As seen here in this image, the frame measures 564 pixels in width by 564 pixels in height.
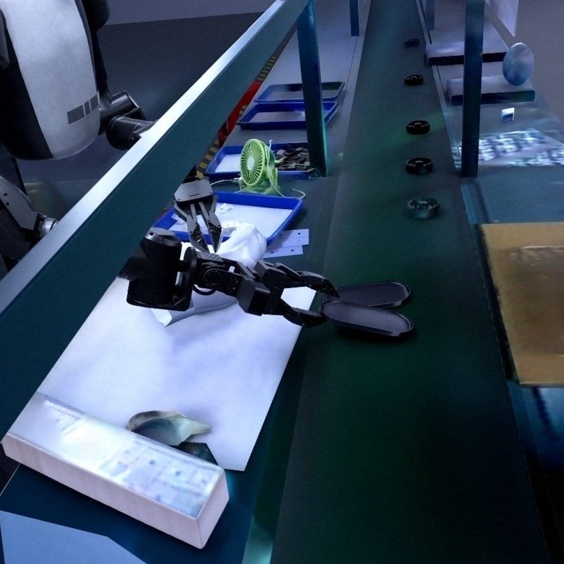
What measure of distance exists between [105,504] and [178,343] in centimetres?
39.5

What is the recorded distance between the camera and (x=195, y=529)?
0.86 meters

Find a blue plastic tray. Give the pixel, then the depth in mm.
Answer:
(249, 200), 1816 mm

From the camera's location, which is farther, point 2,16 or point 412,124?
point 412,124

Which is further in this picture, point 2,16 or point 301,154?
point 301,154

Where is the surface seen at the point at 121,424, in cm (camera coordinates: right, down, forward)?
(-26.7, 23.7, 111.0)

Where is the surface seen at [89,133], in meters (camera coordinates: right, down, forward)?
(-0.397, -0.305, 1.374)

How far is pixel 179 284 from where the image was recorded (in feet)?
3.85

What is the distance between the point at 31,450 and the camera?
3.333ft

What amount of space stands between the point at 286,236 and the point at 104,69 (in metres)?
0.60

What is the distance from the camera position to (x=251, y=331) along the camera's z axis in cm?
130.8

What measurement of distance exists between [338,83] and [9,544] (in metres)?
2.31

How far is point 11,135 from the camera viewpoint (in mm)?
1278

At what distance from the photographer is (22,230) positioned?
1.03m

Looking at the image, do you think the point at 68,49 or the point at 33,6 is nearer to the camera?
the point at 33,6

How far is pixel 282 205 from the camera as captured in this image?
1.79m

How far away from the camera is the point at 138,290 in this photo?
110.5 centimetres

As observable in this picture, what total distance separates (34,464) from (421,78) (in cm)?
227.0
